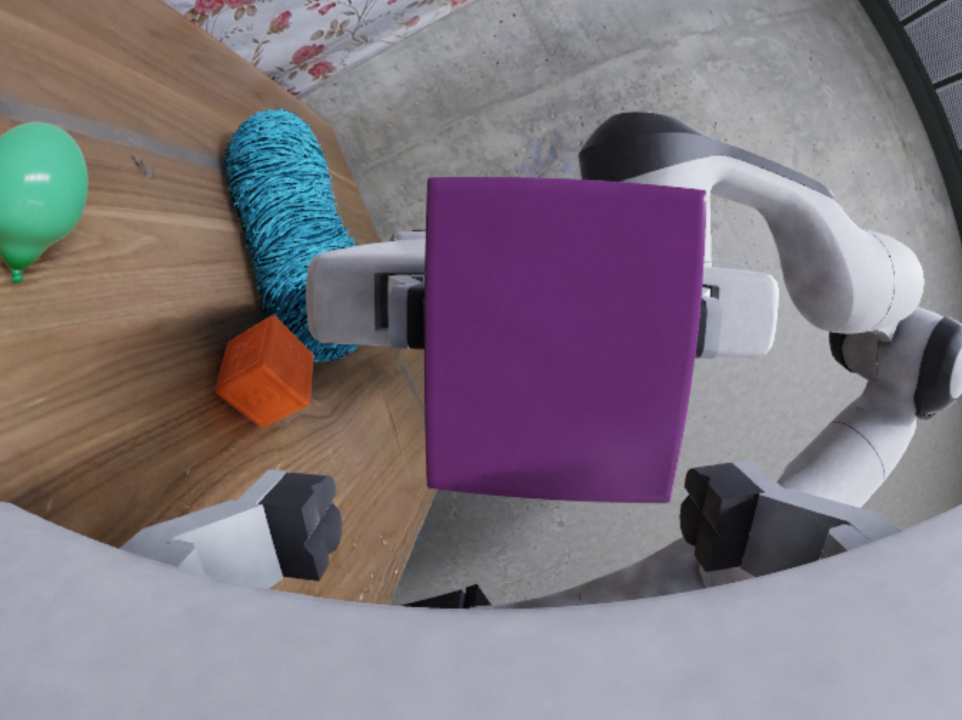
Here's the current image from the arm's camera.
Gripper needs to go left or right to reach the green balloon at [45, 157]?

Left.

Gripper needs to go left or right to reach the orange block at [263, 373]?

Left.

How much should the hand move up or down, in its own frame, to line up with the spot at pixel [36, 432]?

Down 1.8 cm.

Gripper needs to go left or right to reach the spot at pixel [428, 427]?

Left.

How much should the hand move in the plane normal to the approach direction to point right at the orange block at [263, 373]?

Left 16.6 cm, then down 2.3 cm.

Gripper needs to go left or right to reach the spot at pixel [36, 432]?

Left.

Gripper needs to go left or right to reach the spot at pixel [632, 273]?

Right.

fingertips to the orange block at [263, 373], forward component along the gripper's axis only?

~18.8 cm.

